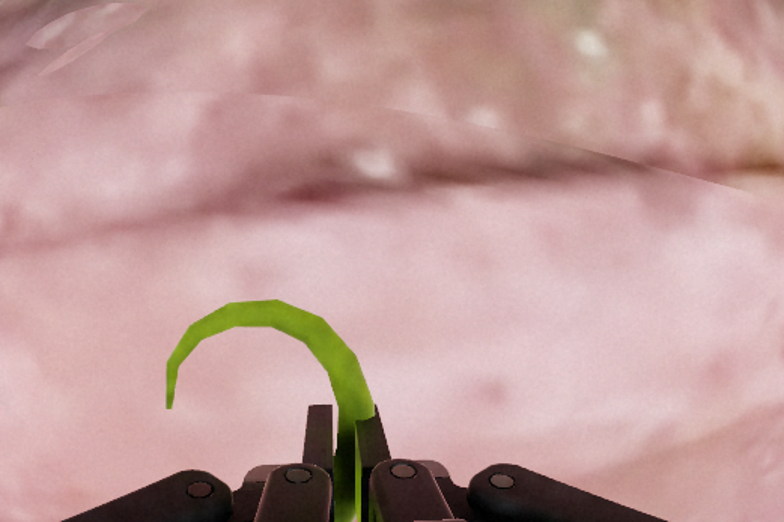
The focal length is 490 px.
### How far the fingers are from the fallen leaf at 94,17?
16.7 centimetres

